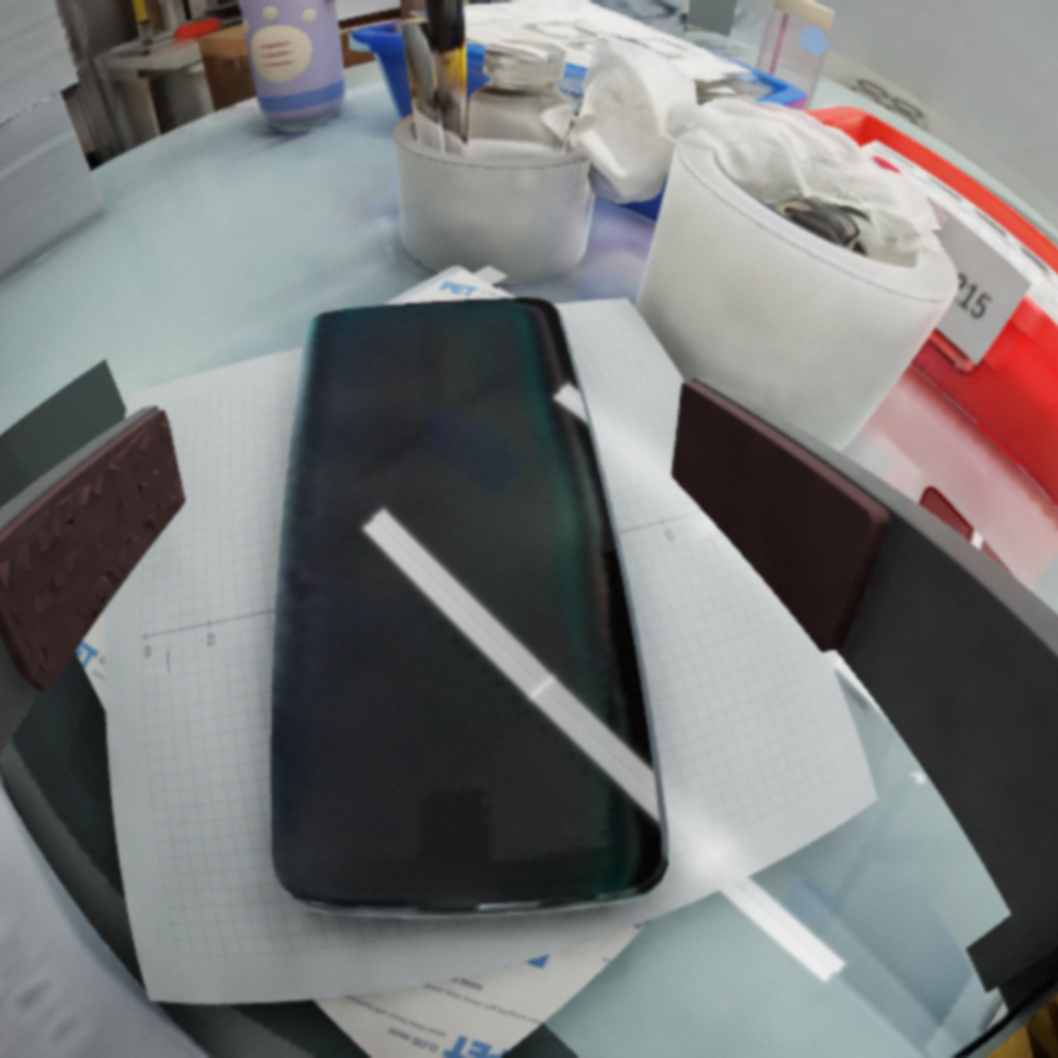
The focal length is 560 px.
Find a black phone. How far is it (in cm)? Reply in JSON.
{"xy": [450, 651], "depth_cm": 10.5}
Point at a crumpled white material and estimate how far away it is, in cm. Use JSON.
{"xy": [643, 122], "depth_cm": 16.8}
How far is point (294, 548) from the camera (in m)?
0.117
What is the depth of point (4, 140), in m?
0.203
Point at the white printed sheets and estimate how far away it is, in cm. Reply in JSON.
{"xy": [436, 1012], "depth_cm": 8.6}
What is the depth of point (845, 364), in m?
0.136
